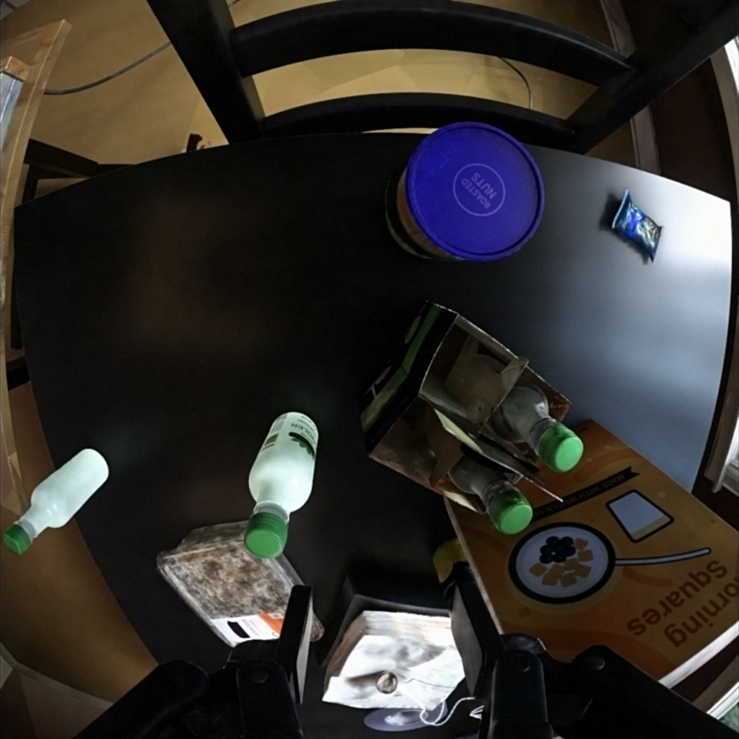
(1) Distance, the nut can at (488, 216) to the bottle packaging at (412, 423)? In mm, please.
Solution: 210
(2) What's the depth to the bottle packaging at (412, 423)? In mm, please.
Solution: 353
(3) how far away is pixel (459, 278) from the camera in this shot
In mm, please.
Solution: 333
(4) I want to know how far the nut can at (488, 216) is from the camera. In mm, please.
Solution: 201
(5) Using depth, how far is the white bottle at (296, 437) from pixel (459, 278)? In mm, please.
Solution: 203
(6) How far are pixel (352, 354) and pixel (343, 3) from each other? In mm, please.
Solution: 299
